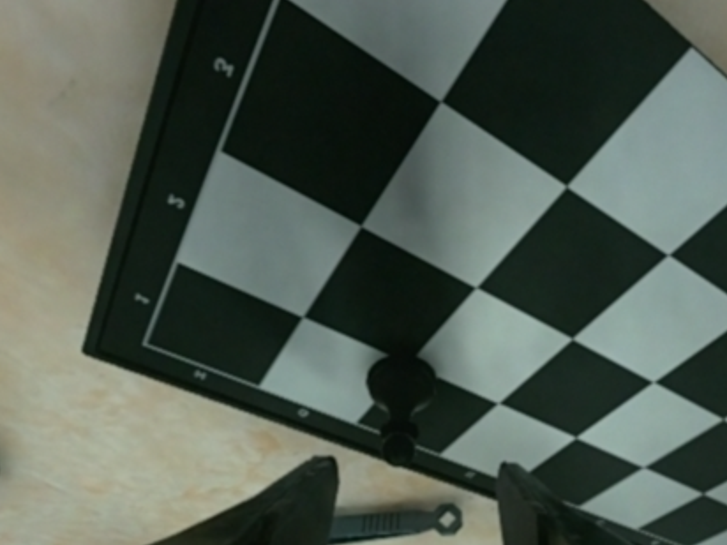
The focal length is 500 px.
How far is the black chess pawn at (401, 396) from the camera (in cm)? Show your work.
Actual size ≈ 3.3 cm
Edge pixels: (401, 354), (401, 466)
Apparent size = 466 - 354 = 112 px
Distance from the camera = focal length × actual size / apparent size = 500 × 3.3 / 112 = 14.7 cm
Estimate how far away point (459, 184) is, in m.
0.12
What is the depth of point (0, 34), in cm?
13.2
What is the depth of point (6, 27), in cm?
13.1
